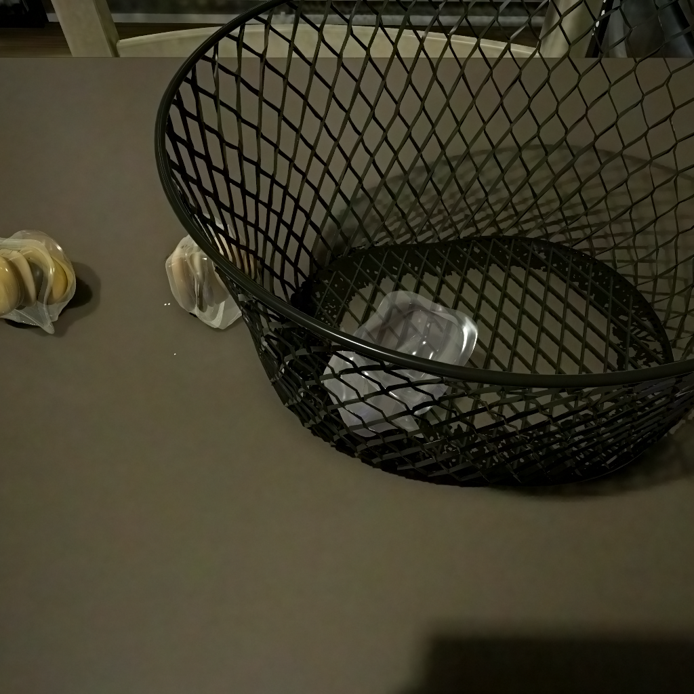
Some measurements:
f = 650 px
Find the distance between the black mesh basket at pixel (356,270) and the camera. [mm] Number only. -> 279
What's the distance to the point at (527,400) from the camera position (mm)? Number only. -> 142
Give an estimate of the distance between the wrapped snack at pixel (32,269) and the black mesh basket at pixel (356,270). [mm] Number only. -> 127
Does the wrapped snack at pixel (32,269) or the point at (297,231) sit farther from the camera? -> point at (297,231)
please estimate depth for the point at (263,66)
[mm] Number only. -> 214
